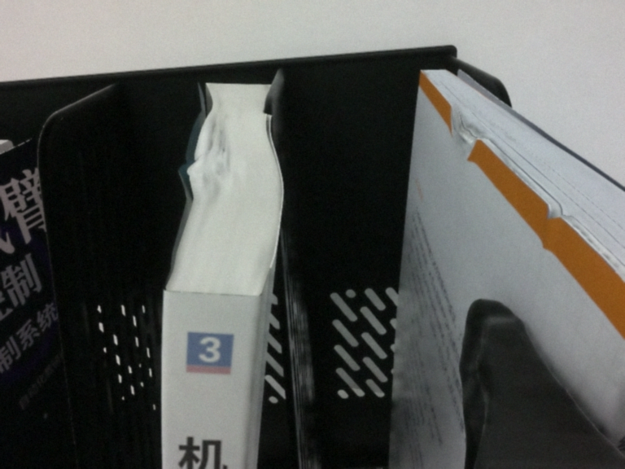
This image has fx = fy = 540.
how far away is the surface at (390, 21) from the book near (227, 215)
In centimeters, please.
24.5 centimeters.

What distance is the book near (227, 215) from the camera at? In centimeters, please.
10.7 centimeters.

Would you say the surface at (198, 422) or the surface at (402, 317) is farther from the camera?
The surface at (402, 317).

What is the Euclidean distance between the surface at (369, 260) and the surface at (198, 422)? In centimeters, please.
22.2 centimeters.

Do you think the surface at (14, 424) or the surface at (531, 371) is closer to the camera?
The surface at (531, 371).

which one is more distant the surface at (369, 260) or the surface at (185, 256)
The surface at (369, 260).

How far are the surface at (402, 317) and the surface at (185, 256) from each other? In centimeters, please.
18.9 centimeters.

